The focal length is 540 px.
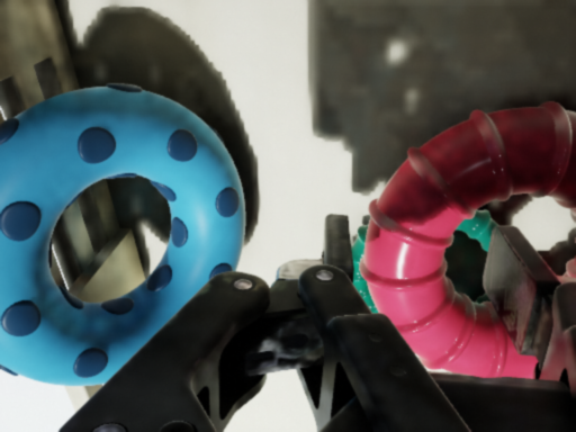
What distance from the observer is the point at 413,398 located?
8.2cm

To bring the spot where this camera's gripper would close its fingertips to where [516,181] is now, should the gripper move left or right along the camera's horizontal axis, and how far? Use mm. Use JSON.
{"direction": "right", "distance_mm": 24}

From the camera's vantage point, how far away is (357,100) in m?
0.179

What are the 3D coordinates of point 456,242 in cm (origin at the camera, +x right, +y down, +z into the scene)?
(6.2, 1.0, 20.0)

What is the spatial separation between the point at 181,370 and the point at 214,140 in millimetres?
99

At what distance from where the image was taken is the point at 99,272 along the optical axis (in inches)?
8.02

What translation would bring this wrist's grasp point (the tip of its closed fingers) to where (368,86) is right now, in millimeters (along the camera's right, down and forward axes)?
(-14, -51, 5)

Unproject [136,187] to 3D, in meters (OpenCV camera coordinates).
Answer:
(-0.060, -0.011, 0.215)

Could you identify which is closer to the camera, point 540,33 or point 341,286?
point 341,286

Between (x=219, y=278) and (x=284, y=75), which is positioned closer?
(x=219, y=278)

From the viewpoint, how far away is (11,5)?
0.162m

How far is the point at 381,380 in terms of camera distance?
86 millimetres

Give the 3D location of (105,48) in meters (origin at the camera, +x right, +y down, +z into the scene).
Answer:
(-0.063, -0.058, 0.187)

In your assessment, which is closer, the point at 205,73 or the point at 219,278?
the point at 219,278

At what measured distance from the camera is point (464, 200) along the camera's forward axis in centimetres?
15.4

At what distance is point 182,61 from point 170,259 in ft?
0.224

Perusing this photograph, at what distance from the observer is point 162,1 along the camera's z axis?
175mm

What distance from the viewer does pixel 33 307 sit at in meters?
0.147

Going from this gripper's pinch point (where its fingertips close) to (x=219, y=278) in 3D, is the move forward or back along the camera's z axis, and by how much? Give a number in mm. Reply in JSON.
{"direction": "back", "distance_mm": 50}

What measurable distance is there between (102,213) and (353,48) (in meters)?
0.116

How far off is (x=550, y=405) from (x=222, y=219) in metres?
0.118

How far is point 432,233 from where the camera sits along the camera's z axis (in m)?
0.158

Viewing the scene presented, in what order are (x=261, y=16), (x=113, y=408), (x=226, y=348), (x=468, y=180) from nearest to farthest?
1. (x=113, y=408)
2. (x=226, y=348)
3. (x=468, y=180)
4. (x=261, y=16)

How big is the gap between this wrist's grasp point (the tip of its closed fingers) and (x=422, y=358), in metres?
0.041

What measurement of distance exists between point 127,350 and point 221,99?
0.293 ft

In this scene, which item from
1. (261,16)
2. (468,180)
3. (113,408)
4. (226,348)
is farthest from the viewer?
(261,16)

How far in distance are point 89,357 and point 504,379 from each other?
118mm
